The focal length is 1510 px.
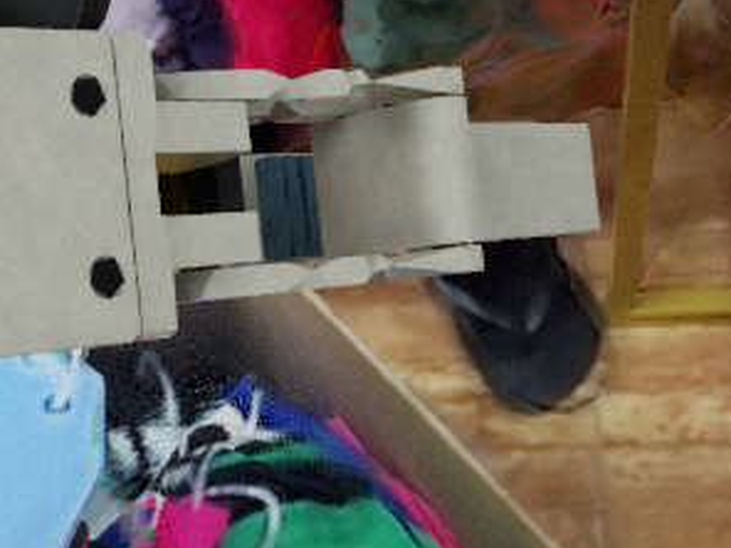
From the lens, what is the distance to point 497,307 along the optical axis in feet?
3.896

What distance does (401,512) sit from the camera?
83.1 cm

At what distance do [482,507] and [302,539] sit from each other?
106 millimetres

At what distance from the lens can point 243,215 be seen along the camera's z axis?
20.6 centimetres

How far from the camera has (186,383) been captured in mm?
924

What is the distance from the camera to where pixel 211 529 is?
2.623 feet

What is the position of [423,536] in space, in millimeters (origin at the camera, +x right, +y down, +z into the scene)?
(31, 142, 825)

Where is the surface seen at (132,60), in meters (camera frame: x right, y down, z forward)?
(-0.030, -0.028, 0.193)

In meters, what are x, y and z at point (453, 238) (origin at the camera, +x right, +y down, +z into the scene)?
(0.013, -0.005, 0.228)

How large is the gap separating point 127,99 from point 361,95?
0.190ft

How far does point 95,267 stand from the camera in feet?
0.613

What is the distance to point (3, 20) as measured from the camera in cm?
21.5

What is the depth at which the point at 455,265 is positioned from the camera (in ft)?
0.744

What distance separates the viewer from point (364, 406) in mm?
816

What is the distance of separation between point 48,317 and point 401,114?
0.237 ft
